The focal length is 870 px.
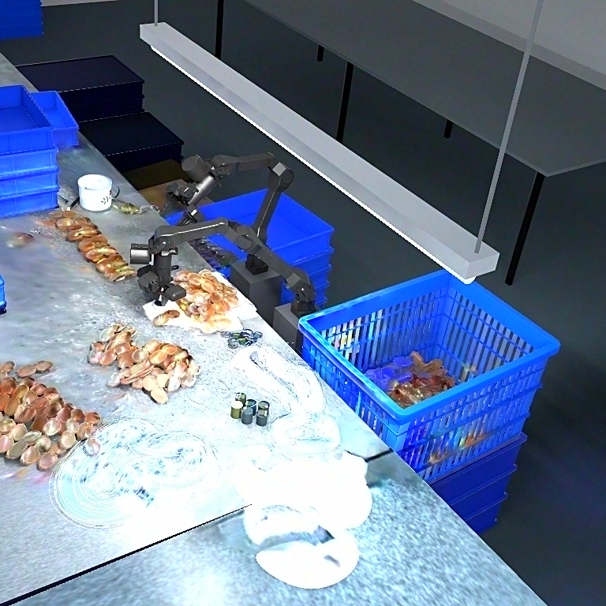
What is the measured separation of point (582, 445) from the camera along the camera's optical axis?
11.954ft

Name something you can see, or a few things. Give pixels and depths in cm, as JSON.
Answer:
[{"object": "large blue crate", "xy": [544, 346], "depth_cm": 279.5}]

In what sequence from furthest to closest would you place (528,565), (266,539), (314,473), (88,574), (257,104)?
1. (528,565)
2. (314,473)
3. (266,539)
4. (88,574)
5. (257,104)

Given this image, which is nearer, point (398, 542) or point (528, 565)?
point (398, 542)

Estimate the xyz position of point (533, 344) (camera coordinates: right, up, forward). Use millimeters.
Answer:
(752, -135, 2828)

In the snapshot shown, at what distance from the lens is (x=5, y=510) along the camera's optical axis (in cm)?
213.7

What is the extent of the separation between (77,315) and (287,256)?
951 millimetres

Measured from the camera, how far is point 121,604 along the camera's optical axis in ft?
6.421

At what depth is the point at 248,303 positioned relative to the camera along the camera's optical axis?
9.713ft

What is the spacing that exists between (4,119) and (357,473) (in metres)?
2.016

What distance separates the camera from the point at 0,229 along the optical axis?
3186 mm

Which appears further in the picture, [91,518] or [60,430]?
[60,430]

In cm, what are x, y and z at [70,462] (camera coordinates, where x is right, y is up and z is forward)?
(-60.9, -41.9, 227.4)

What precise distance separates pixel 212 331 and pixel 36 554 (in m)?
0.964

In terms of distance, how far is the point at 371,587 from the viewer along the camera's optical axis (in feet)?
6.768

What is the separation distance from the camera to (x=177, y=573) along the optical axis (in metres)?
2.040

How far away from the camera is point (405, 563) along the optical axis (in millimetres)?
2130

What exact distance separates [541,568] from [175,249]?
1.712 metres
